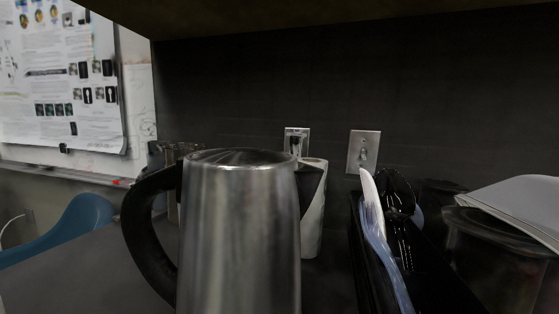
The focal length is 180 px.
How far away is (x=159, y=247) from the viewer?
226mm

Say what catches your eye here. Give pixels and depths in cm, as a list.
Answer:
- black serving spoon (391, 181): 26.1 cm
- silver electric kettle (248, 263): 14.7 cm
- black dish rack (378, 302): 15.2 cm
- utensils (376, 241): 18.8 cm

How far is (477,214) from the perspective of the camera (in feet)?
0.737

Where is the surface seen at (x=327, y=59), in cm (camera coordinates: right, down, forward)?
(11.4, -23.3, 42.2)

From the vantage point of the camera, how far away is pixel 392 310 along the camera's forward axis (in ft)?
0.408

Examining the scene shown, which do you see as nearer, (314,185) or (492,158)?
(314,185)

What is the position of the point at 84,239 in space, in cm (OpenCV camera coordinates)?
(-43.9, 18.7, 40.0)

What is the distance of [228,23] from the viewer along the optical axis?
1.397ft

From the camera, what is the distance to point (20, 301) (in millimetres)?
261

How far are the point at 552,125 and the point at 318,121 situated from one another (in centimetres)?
43.8

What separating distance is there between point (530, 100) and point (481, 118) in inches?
3.02

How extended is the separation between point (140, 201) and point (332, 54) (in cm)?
46.0

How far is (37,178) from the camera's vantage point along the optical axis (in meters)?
1.103

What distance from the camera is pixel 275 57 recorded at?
0.453 meters

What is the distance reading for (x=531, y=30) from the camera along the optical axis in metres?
0.326

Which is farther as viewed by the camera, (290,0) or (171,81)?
(171,81)

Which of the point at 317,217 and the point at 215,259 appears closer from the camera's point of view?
the point at 215,259

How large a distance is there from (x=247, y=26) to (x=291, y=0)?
5.54 inches
